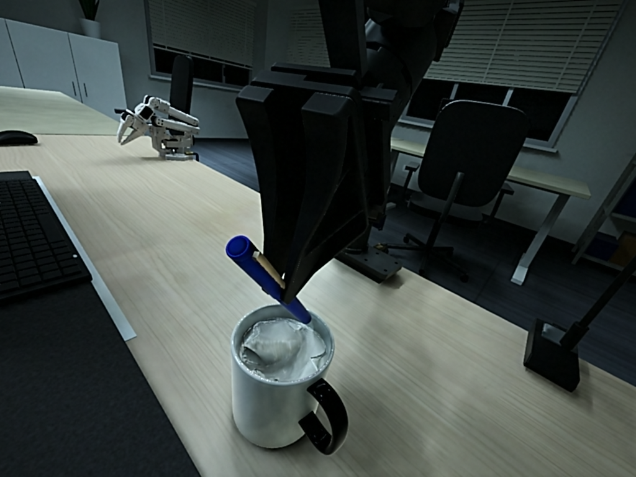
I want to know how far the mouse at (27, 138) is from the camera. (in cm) 82.7
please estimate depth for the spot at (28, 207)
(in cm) 47.7
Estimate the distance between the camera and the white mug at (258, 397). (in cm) 19.7
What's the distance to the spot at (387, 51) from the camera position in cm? 16.8
